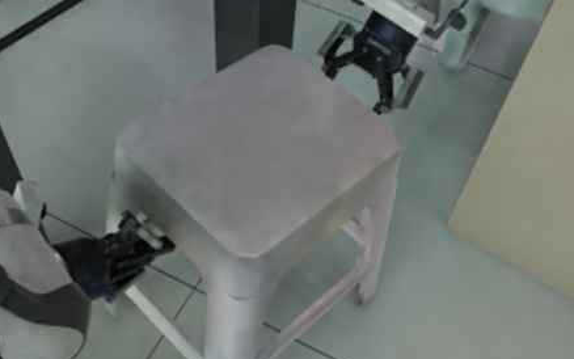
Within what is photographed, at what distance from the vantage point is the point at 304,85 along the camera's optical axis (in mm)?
937

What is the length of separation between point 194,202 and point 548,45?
0.520 metres

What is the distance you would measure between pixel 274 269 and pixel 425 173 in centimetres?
66.3

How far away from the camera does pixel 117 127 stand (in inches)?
55.58

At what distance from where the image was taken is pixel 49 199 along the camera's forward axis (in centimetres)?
129.7

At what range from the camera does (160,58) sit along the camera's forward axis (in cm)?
153.8

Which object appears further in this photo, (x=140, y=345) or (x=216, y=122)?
(x=140, y=345)

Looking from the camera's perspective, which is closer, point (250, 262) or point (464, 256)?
point (250, 262)

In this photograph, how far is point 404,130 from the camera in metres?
1.460

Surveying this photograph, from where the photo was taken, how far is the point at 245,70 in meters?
0.942

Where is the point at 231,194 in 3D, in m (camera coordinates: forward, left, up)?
(0.803, 0.066, -0.018)

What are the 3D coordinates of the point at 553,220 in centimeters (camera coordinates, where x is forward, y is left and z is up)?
(113.7, -43.9, -6.8)

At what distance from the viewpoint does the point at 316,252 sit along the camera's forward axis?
126.9cm

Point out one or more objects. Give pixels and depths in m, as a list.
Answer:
- stool [302, 157]: 0.853 m

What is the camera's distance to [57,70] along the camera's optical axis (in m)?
1.496

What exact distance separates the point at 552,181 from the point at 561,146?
0.255ft

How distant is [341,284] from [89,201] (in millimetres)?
539

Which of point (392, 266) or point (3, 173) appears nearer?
point (3, 173)
